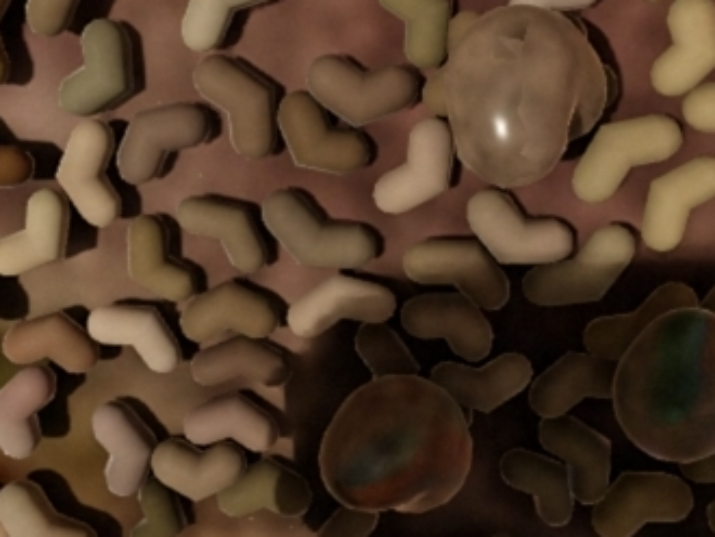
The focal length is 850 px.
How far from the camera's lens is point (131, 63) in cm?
13.8

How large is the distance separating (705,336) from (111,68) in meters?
0.10

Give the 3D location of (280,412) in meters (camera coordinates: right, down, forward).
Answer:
(-0.015, 0.027, 0.167)

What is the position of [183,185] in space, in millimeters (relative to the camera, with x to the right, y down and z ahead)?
(-31, -15, 150)

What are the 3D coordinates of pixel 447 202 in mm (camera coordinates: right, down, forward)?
(16, -12, 151)

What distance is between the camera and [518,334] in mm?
161

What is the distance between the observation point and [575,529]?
0.18 meters

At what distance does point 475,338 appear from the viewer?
153mm

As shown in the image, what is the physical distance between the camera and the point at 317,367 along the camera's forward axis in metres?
0.16

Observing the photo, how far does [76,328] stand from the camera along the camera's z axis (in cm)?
15.4

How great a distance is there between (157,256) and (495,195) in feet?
0.20

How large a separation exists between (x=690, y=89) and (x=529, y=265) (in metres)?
0.04

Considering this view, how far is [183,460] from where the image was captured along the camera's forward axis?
0.16m

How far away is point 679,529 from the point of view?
177 mm

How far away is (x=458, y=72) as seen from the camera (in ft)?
0.40
